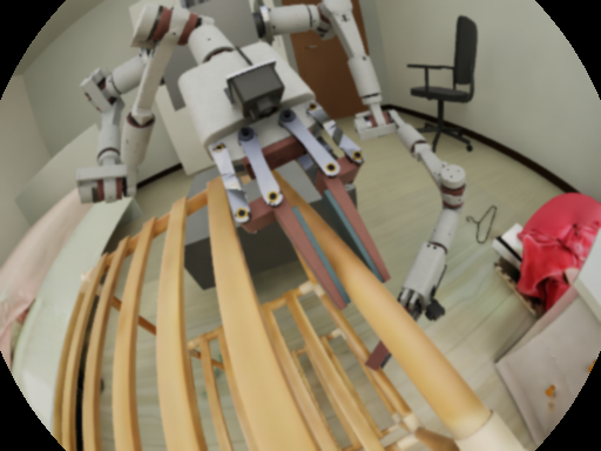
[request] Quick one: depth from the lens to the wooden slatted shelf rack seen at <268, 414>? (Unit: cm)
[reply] 6.5
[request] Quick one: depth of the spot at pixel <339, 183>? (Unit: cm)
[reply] 12.3
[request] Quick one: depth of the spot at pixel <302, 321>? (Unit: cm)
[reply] 36.2
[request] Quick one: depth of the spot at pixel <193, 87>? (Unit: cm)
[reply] 13.1
